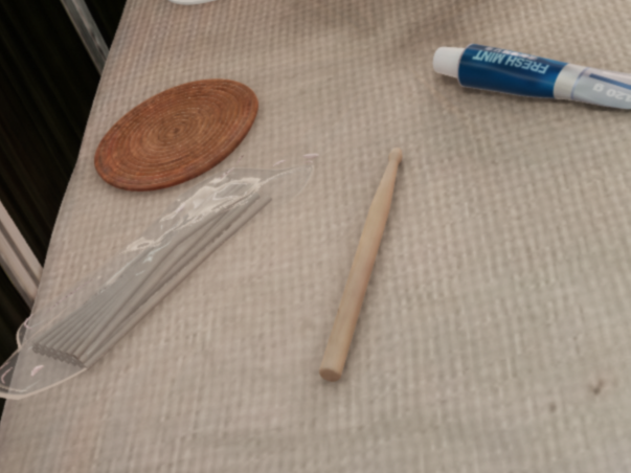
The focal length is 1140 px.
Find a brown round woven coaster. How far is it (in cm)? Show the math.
Location: (149, 153)
Edges: (98, 174), (256, 95)
Apparent size = √((256 - 98)² + (174 - 95)²) = 177 px
True size ≈ 16.5 cm
Distance = focal length · true size / apparent size = 1140 · 16.5 / 177 = 106.3 cm
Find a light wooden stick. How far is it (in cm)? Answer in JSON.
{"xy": [355, 305], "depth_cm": 80.3}
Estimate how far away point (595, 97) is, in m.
0.883
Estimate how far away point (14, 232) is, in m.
1.231
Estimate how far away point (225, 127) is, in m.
1.053
